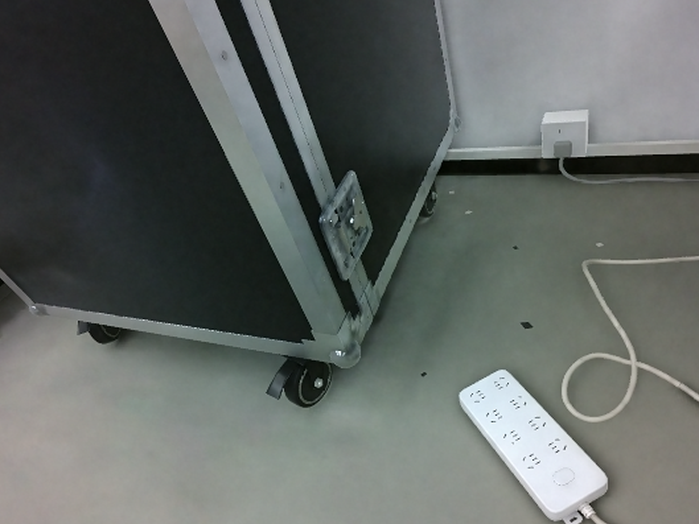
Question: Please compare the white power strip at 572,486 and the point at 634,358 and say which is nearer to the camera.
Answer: the white power strip at 572,486

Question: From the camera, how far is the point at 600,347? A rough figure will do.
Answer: around 83 cm

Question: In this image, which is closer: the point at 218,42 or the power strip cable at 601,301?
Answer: the point at 218,42

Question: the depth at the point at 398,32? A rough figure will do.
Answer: around 86 cm

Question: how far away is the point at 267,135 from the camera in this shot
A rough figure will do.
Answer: around 55 cm

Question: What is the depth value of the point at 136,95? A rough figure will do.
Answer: around 54 cm

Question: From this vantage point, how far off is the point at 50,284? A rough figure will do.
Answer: around 98 cm

